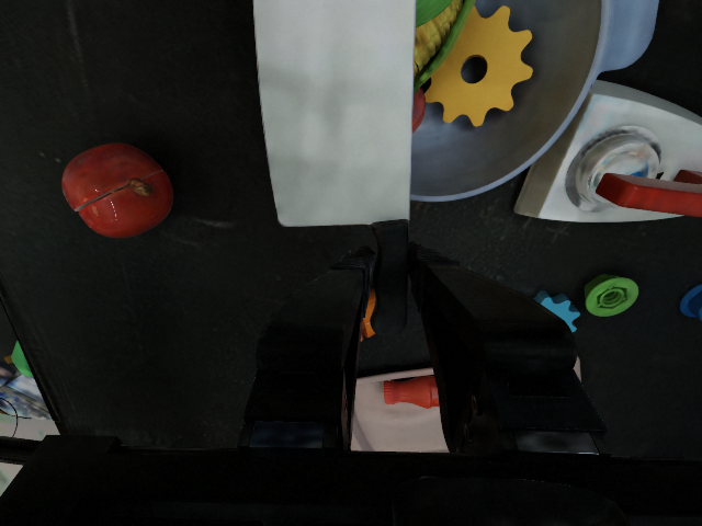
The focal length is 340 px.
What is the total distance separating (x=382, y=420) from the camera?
34.9 centimetres

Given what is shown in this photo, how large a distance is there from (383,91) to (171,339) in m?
0.283

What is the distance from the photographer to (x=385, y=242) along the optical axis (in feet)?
0.440

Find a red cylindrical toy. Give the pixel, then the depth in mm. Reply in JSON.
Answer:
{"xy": [408, 391], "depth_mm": 295}

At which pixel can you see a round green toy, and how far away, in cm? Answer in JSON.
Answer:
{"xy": [614, 300], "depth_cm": 25.0}

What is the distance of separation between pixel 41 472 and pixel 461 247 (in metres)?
0.232

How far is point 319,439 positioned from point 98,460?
1.65 inches

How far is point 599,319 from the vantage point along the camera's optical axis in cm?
27.4

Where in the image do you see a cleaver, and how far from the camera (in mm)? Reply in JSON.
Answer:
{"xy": [337, 117], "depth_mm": 119}

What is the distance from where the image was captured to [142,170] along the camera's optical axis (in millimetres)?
194

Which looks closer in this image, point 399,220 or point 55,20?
point 399,220

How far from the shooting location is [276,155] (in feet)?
0.414

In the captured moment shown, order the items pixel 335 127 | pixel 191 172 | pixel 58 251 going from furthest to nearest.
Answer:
1. pixel 58 251
2. pixel 191 172
3. pixel 335 127

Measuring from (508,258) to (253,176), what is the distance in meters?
0.186

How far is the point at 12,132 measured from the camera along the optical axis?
0.214 m

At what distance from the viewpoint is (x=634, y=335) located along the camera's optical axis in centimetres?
28.1

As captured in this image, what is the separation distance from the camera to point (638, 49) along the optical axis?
0.137m

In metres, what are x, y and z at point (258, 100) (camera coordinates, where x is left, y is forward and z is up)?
(0.054, 0.199, 0.094)

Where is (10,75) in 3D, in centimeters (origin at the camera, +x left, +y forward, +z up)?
(19.6, 19.7, 10.8)
